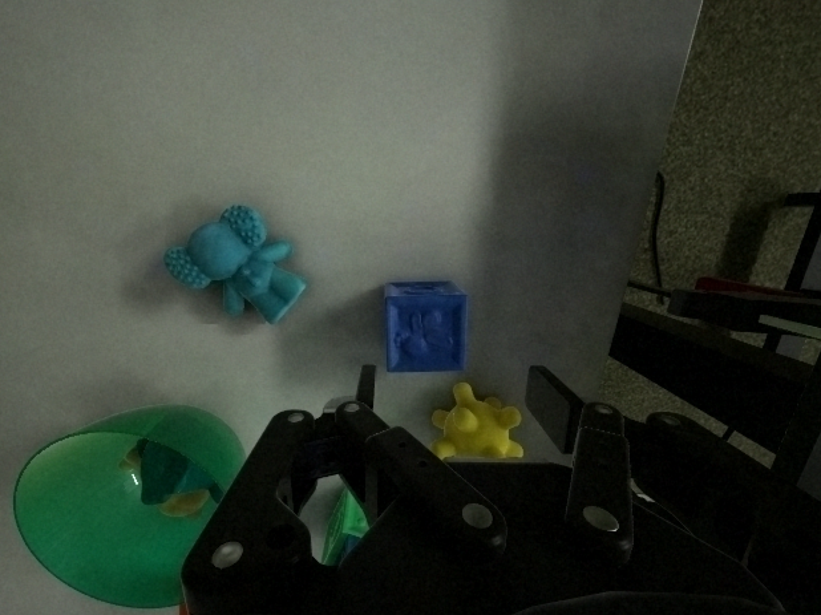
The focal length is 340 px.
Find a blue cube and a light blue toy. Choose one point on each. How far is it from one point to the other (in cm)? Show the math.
Blue cube: pixel (437, 306), depth ~ 22.2 cm
Light blue toy: pixel (242, 238), depth ~ 23.3 cm
Offset across the image ~ 14.0 cm
Depth offset = 23.3 - 22.2 = 1.1 cm
Total distance = sqrt(offset across the image**2 + depth offset**2) = sqrt(14.0**2 + 1.1**2) = 14.0 cm
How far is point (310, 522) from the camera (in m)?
0.335
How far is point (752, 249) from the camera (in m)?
0.887
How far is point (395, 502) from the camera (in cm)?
8.3
